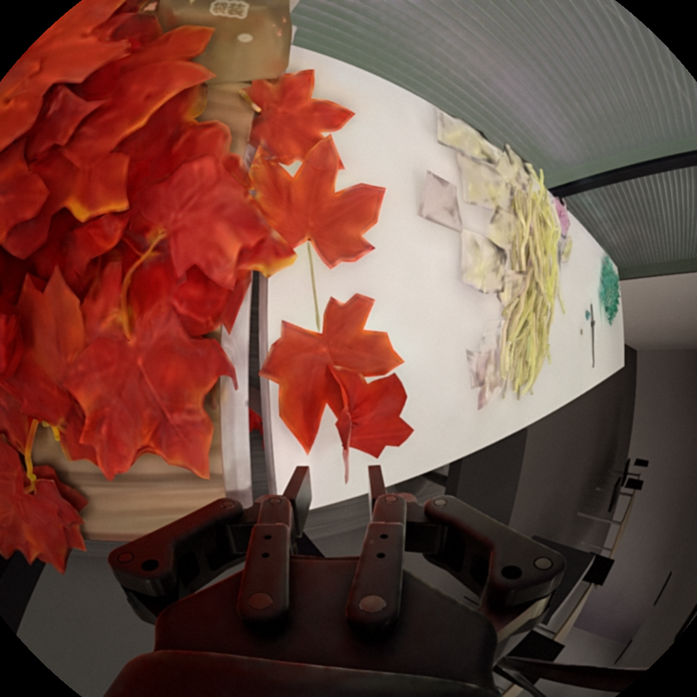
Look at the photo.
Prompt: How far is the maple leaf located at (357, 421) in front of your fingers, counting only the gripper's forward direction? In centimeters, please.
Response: 8.6

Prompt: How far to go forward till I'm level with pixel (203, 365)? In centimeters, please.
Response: 2.4

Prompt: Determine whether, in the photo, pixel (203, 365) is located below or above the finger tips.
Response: above

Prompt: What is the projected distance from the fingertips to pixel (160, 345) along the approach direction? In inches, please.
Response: 0.2

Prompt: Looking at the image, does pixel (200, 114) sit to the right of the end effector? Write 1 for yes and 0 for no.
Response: 0

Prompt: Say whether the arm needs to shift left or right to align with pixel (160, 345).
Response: left

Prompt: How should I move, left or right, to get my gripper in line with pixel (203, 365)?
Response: left

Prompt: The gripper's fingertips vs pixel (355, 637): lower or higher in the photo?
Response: higher

